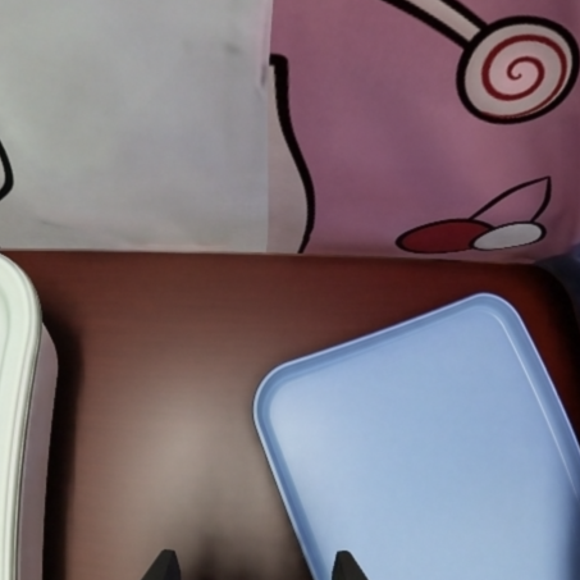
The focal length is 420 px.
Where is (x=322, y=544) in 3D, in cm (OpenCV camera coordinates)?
(2.2, 15.6, 22.8)

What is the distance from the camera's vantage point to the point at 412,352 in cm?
29.4

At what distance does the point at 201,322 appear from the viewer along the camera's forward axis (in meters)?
0.287

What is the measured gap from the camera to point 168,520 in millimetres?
225

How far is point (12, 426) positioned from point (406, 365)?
0.810 feet

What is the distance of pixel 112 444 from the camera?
9.47 inches

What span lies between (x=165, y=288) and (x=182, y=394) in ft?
0.258

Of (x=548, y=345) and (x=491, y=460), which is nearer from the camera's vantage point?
(x=491, y=460)

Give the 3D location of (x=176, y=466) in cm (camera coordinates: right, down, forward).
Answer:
(-7.0, 11.0, 24.1)

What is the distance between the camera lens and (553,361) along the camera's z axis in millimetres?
309

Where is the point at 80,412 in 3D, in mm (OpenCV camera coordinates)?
(-136, 82, 246)

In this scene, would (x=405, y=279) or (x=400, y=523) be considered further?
(x=405, y=279)

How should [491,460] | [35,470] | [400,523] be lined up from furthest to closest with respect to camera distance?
[491,460] → [400,523] → [35,470]

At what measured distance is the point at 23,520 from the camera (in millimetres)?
164

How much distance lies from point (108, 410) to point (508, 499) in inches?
11.21

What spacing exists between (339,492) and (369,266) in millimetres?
168

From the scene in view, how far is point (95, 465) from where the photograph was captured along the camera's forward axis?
23.3 cm

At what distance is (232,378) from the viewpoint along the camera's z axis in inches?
10.72

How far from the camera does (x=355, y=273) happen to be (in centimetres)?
32.1

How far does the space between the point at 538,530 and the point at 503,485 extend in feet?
0.166

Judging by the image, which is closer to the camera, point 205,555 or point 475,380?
point 205,555

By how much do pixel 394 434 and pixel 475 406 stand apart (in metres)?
0.068

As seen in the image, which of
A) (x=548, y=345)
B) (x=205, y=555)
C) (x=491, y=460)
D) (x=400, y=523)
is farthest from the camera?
(x=548, y=345)
